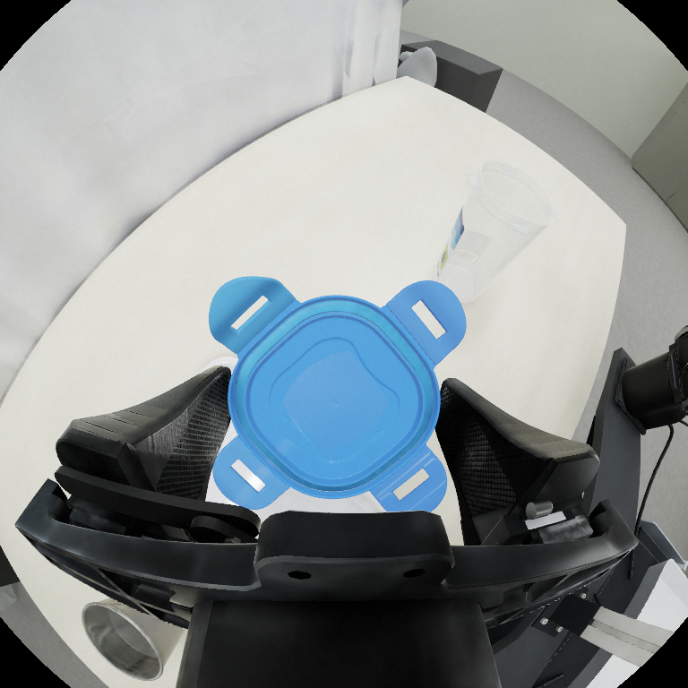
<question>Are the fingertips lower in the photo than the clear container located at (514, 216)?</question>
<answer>Yes</answer>
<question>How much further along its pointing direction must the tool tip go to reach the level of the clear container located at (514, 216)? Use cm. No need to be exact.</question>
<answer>11 cm</answer>
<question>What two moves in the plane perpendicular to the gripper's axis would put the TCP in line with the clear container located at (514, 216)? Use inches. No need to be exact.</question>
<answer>Right by 5 in / up by 3 in</answer>
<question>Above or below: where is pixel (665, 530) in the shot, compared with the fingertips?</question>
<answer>Below</answer>
